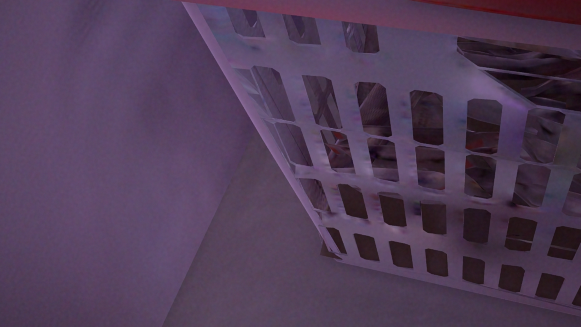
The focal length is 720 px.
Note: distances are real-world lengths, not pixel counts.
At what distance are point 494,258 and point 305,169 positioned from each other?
92mm

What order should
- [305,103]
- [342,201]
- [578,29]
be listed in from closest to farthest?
[578,29] < [305,103] < [342,201]

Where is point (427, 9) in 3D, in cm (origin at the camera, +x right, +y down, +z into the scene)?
(3.1, -3.5, 16.1)

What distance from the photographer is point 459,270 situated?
1.077 ft

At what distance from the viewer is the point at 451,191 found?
0.264 m

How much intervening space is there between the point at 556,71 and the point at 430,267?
108mm

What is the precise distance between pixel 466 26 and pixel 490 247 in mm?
156

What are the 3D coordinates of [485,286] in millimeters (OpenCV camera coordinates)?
(91, 58, 336)

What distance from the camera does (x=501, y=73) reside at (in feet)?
1.083

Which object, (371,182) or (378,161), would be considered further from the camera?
(378,161)

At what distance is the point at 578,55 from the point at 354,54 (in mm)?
154

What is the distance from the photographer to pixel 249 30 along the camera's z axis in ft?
0.928

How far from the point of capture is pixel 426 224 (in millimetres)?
312

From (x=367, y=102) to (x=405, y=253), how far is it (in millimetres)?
73

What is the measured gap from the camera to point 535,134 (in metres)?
0.294

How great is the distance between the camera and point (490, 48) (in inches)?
15.29

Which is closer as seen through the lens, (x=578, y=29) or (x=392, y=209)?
(x=578, y=29)

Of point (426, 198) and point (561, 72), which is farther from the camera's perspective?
point (561, 72)

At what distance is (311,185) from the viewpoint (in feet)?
1.176

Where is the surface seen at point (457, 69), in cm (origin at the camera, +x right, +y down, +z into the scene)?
(4.7, -2.6, 20.0)

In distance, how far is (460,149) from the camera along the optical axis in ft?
0.777

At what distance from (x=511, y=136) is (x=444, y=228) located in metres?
0.096

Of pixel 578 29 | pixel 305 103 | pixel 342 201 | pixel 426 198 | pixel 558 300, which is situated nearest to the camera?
pixel 578 29
